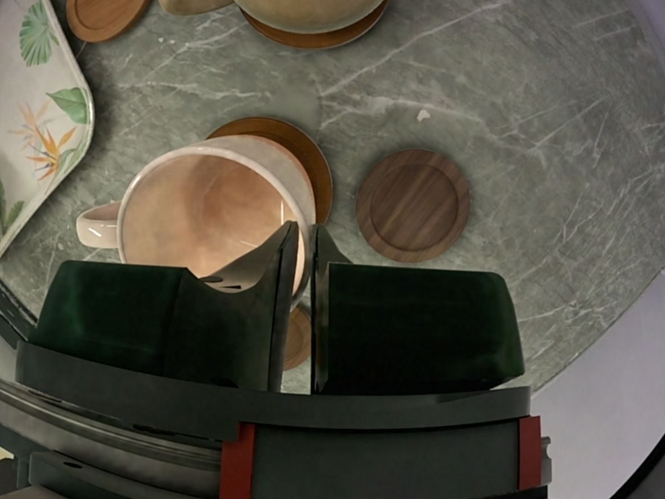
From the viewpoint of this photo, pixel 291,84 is 223 millimetres away.
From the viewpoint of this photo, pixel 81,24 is 184 millimetres away.
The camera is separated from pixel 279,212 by 214 millimetres.
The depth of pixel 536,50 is 206 millimetres.
